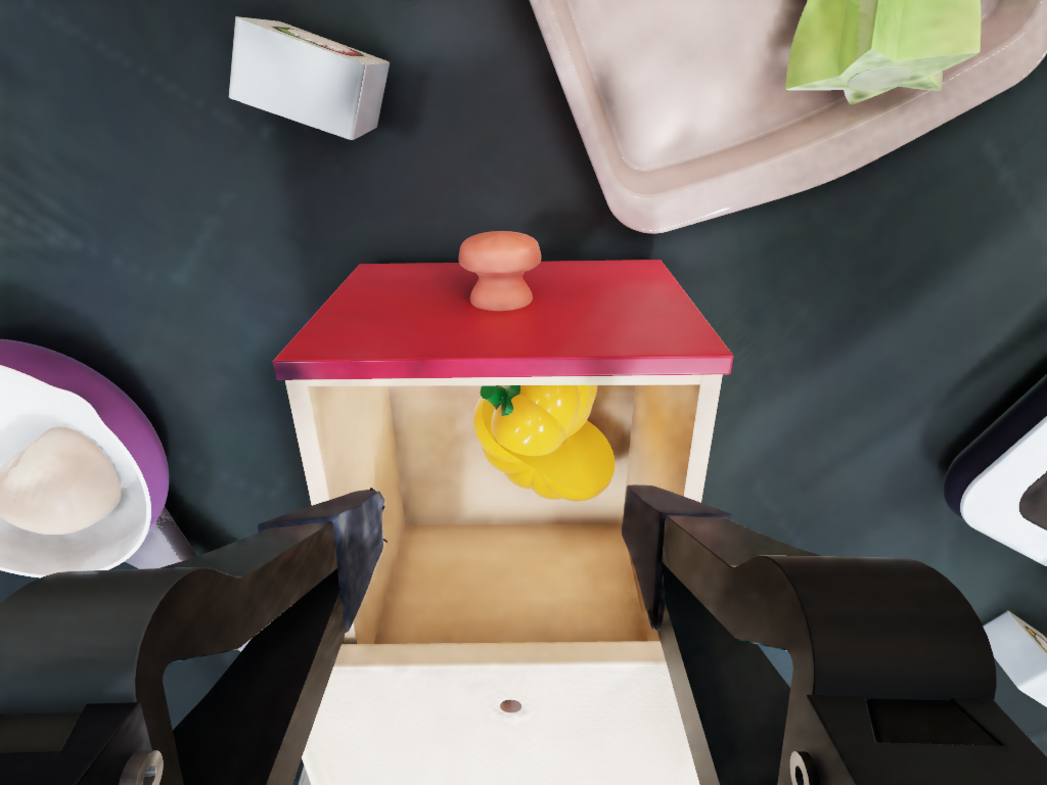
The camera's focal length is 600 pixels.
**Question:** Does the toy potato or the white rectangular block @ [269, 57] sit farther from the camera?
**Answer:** toy potato

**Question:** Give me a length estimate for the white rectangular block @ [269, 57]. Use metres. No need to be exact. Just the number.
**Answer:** 0.05

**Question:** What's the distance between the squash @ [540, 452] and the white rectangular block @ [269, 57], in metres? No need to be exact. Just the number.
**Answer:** 0.14

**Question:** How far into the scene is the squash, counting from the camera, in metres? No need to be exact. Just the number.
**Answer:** 0.20

